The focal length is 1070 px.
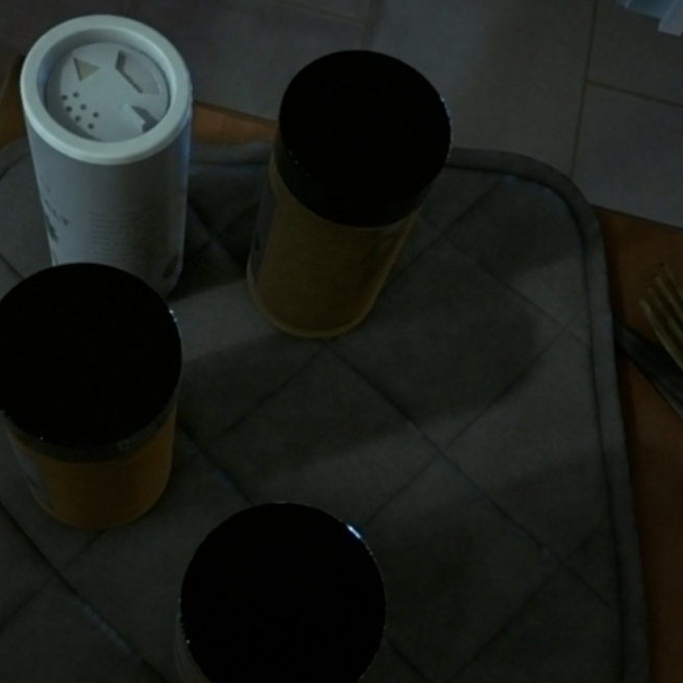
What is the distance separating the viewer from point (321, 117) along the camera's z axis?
0.877 ft

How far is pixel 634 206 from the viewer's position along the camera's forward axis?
1.454 m

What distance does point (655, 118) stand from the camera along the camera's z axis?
4.963 ft

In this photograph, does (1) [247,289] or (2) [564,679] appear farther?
(1) [247,289]

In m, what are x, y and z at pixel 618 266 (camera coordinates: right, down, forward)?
(0.097, -0.026, 0.381)

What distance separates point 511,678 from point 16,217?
0.210 meters

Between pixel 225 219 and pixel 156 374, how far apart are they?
129 millimetres

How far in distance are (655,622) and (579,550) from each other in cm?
3.4

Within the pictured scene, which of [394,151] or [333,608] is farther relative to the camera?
[394,151]

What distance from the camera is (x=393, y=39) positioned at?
1.492 metres

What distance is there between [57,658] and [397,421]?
125 millimetres

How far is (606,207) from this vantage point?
0.390m

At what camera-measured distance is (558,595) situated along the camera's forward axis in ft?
1.071

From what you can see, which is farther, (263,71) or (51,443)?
(263,71)

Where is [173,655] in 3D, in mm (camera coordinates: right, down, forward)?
(-48, 90, 300)

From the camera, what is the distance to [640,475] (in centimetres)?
35.3

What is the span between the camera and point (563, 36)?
5.052ft
